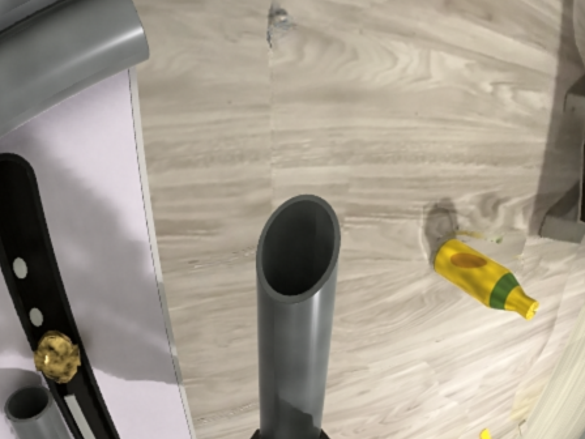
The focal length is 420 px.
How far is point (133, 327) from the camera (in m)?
0.161
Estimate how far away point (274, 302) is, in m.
0.128
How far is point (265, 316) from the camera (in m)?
0.134
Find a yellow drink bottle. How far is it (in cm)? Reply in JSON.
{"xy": [461, 267], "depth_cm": 53.9}
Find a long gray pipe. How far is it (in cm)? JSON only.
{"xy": [298, 339], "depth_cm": 13.3}
